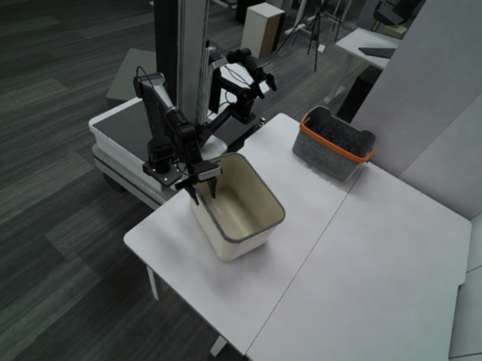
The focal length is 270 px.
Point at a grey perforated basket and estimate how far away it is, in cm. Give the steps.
Pixel: (369, 136)
Endpoints: (299, 126), (365, 161)
Apparent span = sqrt((365 - 299)**2 + (161 - 126)**2) = 75 px
Actual span ~ 35.4 cm
Depth = focal length * actual span / apparent span = 270 * 35.4 / 75 = 127.4 cm
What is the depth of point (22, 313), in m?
1.417
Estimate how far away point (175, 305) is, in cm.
157.2
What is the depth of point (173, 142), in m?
1.373
